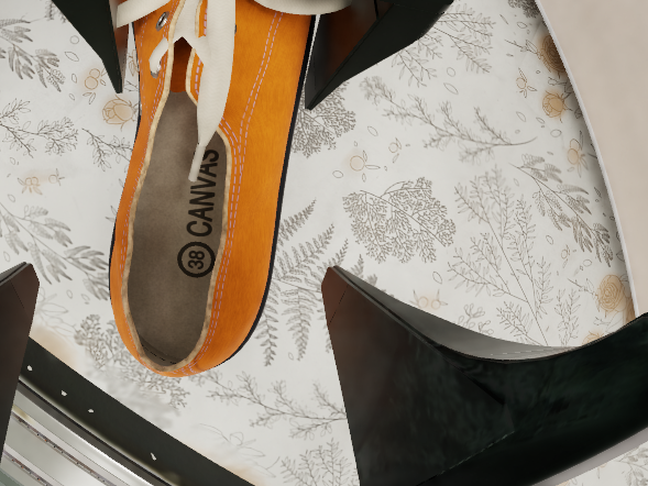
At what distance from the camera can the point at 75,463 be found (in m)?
0.28

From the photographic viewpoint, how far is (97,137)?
28.2 cm

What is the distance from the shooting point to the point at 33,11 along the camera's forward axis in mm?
270

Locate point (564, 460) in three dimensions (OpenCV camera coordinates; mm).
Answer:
(32, 28, 58)

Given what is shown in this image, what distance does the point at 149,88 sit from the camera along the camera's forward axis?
15.1 centimetres

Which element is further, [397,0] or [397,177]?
[397,177]

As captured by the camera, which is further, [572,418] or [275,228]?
[275,228]

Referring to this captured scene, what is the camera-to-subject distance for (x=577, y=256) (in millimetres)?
345

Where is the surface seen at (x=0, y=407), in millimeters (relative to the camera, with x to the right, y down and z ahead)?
(-79, 45, 108)

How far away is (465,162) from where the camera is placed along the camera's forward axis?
12.83 inches

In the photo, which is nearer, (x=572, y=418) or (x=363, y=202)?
(x=572, y=418)

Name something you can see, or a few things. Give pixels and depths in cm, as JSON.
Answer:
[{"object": "orange shoe", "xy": [189, 246], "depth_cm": 20.2}]

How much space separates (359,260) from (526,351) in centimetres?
23.4

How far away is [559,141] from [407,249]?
0.457 feet

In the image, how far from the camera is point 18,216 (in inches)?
10.80

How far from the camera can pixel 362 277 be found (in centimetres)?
31.5

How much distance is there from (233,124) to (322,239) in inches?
6.17

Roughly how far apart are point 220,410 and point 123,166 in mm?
161
